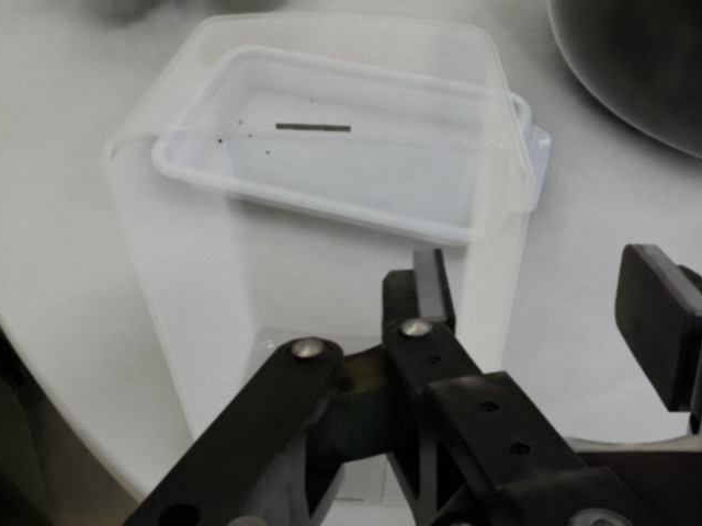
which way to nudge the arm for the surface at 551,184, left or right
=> right
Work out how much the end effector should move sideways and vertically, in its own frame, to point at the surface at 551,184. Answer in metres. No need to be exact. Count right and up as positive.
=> (0.04, -0.03)
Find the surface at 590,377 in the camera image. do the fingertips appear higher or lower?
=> higher
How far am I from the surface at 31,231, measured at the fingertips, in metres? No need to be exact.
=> 0.24
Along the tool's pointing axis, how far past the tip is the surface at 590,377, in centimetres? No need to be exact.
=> 7
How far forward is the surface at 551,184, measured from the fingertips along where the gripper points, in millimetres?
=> 168
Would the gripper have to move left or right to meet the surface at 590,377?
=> right
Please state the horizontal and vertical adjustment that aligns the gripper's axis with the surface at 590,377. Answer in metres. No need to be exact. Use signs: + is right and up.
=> (0.04, -0.08)
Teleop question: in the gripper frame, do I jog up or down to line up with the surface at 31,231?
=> down
